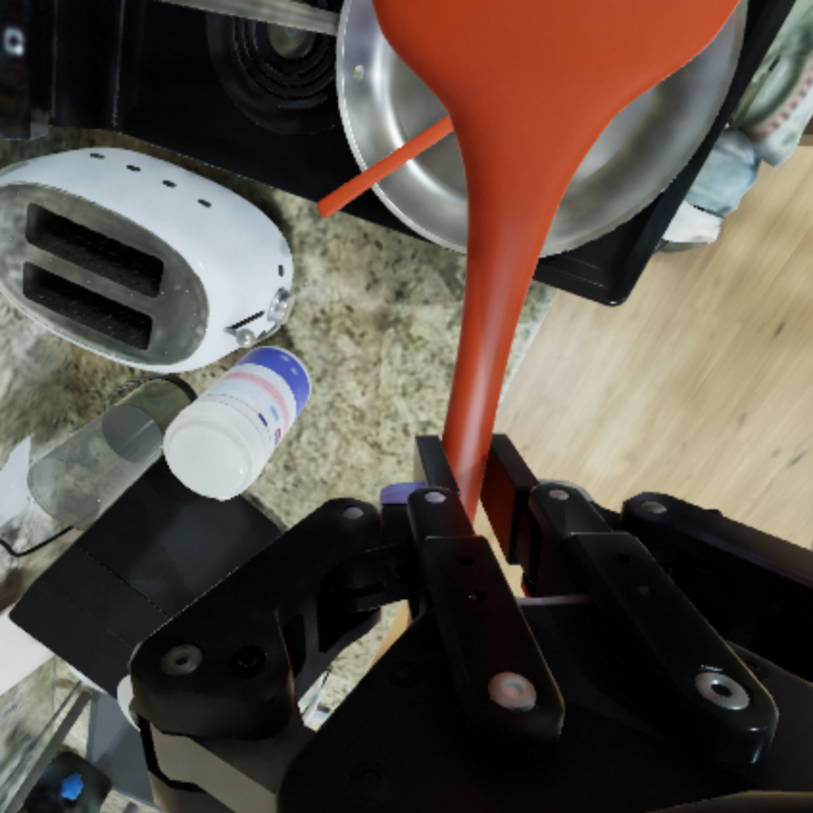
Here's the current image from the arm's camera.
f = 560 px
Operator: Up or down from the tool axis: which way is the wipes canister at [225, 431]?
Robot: Down.
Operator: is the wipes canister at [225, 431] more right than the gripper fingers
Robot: No.
